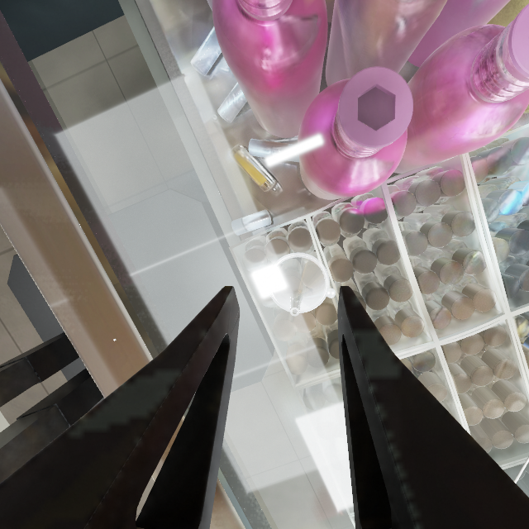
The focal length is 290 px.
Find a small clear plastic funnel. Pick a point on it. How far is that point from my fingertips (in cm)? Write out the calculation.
Where the fingertips would meet: at (287, 298), depth ≈ 10.0 cm
Small clear plastic funnel: at (298, 295), depth ≈ 11.4 cm
Ahead = object depth − fingertip depth = 11.4 − 10.0 = 1.4 cm
Right of the fingertips ≈ 0.3 cm
Down from the fingertips ≈ 0.1 cm
Distance = √(ahead² + right² + down²) = √(1.4² + 0.3² + 0.1²) = 1.4 cm
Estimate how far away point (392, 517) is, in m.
0.045
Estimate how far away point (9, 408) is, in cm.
116.4
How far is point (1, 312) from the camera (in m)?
1.086
